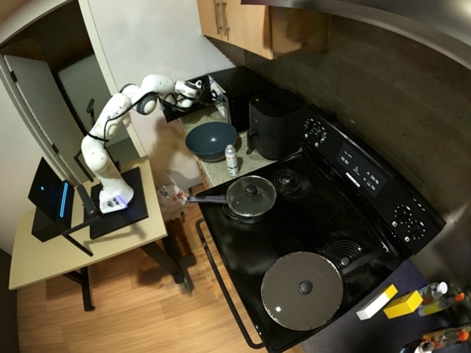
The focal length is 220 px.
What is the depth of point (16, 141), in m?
1.027
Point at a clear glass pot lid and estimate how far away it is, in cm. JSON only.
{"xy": [262, 194], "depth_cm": 81.8}
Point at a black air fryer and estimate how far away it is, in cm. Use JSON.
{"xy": [280, 135], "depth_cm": 104.6}
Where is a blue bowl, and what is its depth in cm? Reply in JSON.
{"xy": [213, 135], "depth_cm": 130.8}
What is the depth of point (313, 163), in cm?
105.8
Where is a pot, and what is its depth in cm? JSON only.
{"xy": [218, 198], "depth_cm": 85.8}
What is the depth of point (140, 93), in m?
0.853
